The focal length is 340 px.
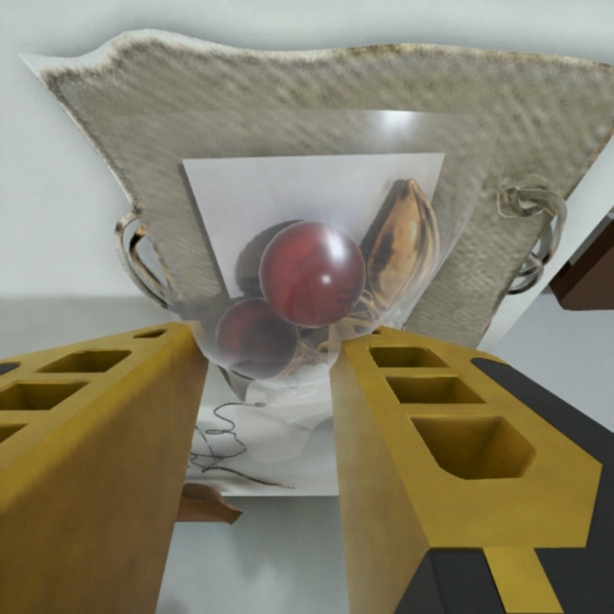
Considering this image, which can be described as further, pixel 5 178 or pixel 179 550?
pixel 179 550

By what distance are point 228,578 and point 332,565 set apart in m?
0.16

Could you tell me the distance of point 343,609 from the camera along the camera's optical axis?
0.48m

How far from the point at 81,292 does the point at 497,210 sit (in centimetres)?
11.8

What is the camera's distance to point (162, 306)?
94 mm

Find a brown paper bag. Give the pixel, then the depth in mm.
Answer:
[205,495], 460 mm

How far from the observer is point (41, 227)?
8.3cm

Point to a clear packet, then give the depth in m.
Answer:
(216, 189), 0.054 m

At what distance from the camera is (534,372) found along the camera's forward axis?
2.181ft

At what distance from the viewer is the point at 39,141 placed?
0.07 metres

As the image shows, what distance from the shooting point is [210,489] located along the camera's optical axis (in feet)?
1.46

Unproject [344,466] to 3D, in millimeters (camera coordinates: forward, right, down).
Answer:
(63, 7, 30)

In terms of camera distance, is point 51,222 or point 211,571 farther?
point 211,571

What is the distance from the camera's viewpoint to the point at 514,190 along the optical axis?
69 mm

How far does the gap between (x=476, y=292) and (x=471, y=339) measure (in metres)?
0.03

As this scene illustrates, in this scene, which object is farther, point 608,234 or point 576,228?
point 608,234

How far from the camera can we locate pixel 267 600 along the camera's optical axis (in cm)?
48.9

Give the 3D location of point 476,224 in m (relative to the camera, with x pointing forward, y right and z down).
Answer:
(0.079, 0.040, -0.019)

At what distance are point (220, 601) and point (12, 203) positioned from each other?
0.61m
